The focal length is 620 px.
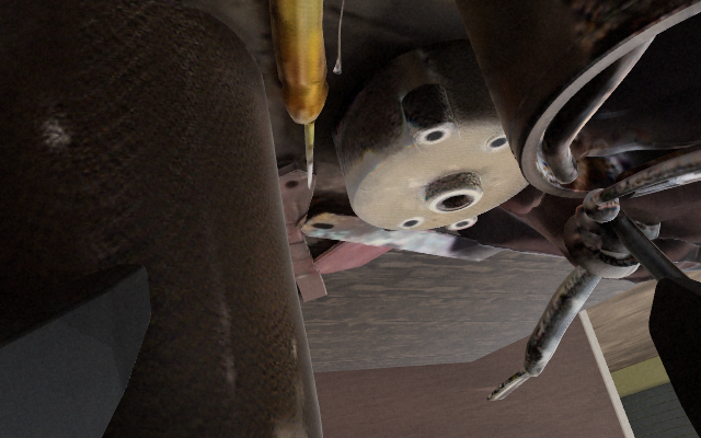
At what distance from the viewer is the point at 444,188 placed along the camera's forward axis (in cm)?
23.4

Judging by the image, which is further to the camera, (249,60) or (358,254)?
(358,254)

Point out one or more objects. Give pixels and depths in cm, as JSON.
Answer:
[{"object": "silvery metal bracket", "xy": [402, 238], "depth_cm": 34.0}, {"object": "yellow handled screwdriver", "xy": [302, 81], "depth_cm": 20.1}]

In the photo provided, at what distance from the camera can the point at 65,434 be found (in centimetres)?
8.1

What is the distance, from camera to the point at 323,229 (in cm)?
31.9

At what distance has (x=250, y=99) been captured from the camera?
19.1 cm

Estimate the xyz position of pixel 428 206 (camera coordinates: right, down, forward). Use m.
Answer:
(0.031, -0.005, 0.244)

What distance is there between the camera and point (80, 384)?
3.31 inches

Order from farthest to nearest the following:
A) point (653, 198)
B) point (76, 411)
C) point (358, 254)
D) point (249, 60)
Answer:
point (358, 254), point (653, 198), point (249, 60), point (76, 411)

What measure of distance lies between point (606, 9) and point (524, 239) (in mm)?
230

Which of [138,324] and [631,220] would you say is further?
[631,220]

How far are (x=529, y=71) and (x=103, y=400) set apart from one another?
4.02 inches

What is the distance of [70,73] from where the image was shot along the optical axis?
0.156m

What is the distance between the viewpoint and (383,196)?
24.2 centimetres

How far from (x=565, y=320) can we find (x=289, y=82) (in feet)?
0.373

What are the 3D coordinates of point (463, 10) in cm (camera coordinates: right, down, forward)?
(3.0, -5.5, 16.3)

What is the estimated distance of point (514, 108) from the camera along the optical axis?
140 mm
